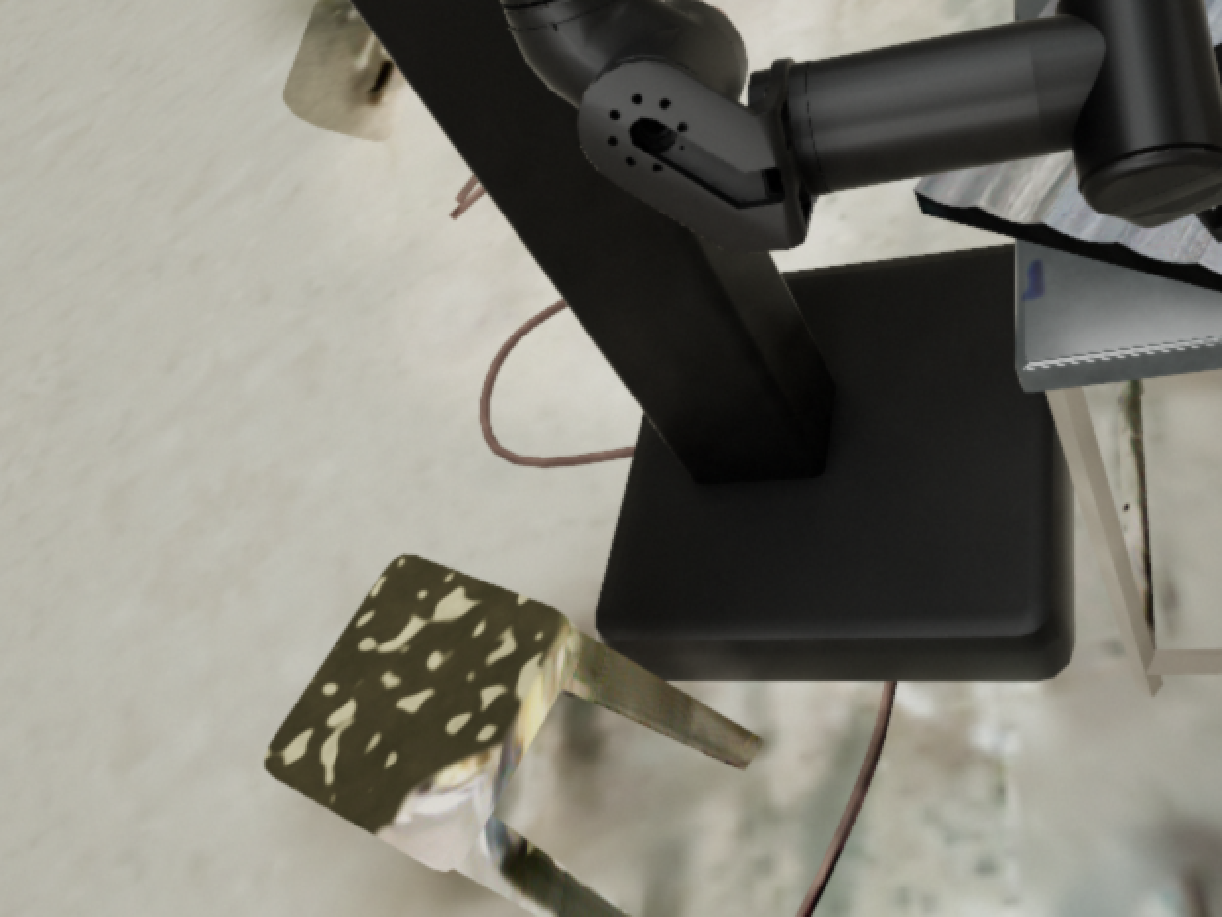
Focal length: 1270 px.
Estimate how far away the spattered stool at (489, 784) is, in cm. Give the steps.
Physical size ≈ 26.3 cm
Opposite edges: (437, 869), (585, 633)
Apparent size = √((585 - 437)² + (869 - 633)²) = 279 px
Distance = focal length × physical size / apparent size = 1270 × 26.3 / 279 = 119.7 cm
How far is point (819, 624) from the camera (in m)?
1.427
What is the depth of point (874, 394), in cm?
159.1
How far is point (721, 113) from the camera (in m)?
0.657
